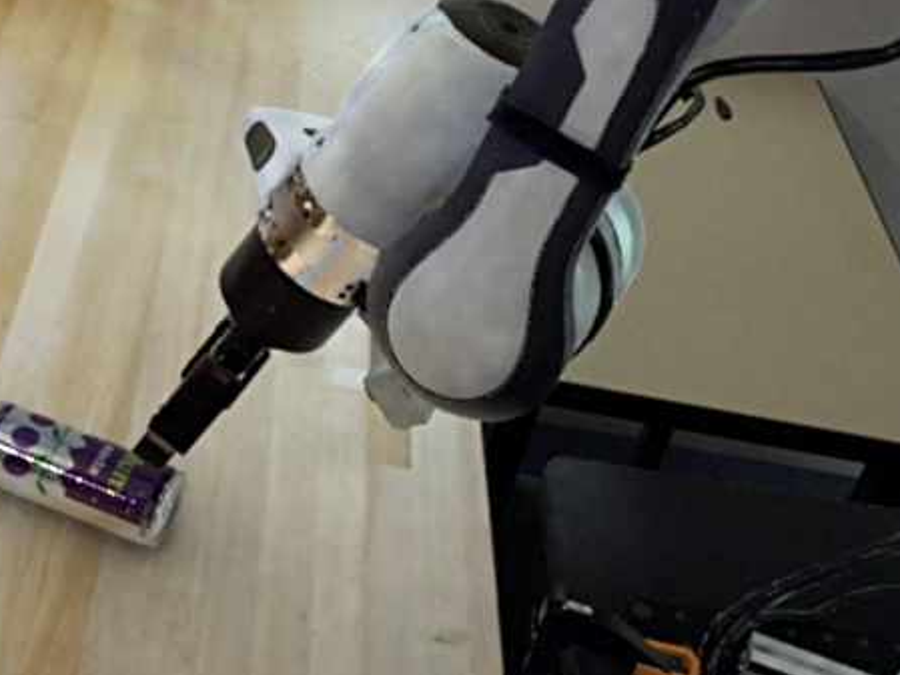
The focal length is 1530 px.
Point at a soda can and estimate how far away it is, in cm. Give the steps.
Location: (139, 515)
Edge pixels: (59, 510), (90, 433)
Span in the image = √((90 − 59)² + (510 − 433)²) = 83 px
Physical span ≈ 5.2 cm
Distance from the camera = focal length × physical span / span in the image = 1530 × 5.2 / 83 = 95.9 cm
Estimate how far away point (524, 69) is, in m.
0.66
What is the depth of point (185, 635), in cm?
93.6
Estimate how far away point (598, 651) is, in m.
0.93
